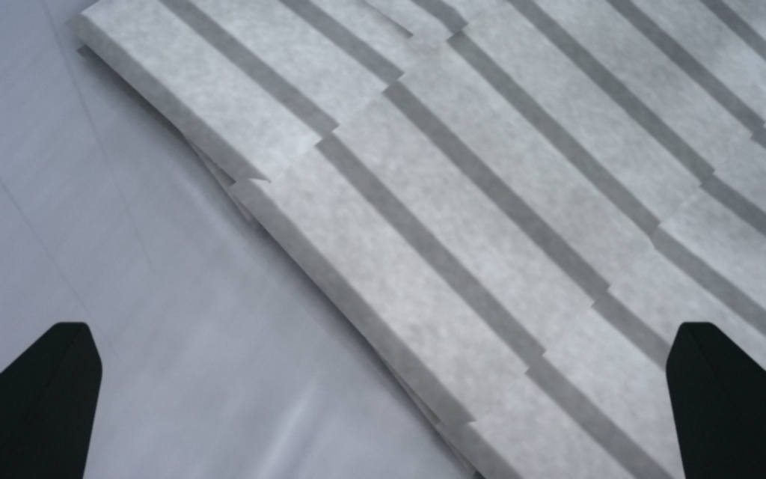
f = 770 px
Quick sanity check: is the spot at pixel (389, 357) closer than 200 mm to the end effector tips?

Yes.

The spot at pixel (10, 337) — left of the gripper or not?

Yes.

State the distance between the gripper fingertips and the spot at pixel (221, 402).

106 mm.

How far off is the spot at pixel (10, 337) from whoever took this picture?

202 mm.

